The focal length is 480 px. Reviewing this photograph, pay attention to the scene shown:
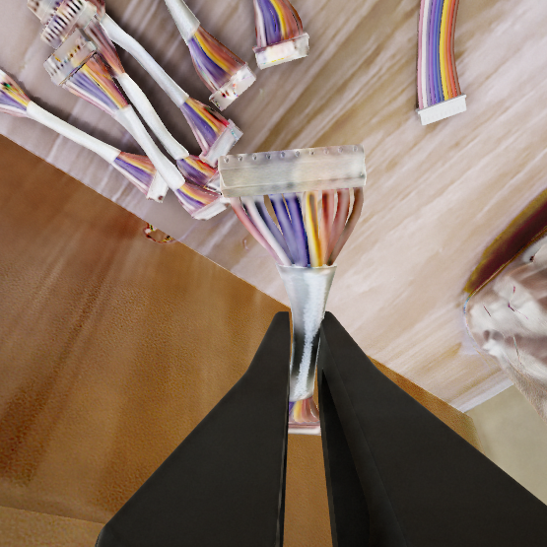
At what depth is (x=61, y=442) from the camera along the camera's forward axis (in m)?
0.167

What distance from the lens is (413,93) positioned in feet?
0.755

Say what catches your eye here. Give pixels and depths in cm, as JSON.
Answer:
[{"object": "multicolored wire connector", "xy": [438, 65], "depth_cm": 21.9}]

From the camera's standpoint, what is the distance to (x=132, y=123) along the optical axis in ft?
0.730

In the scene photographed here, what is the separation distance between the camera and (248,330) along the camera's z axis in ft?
0.904

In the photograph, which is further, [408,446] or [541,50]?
[541,50]

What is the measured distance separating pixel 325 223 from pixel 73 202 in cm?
18.8

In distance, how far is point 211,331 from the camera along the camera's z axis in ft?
0.833

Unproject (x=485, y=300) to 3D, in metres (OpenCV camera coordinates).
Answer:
(0.125, 0.016, 0.283)

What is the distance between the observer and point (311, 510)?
222 mm

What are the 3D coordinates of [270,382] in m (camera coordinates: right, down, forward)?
(-0.001, 0.019, 0.084)

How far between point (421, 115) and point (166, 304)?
0.154 m

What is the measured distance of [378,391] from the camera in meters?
0.080

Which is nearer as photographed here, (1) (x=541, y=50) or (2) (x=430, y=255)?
(1) (x=541, y=50)

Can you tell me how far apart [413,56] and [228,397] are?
0.197 metres

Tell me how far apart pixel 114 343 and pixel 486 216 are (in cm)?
21.0

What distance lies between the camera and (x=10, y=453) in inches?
6.06

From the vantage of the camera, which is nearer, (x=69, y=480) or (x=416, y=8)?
(x=69, y=480)
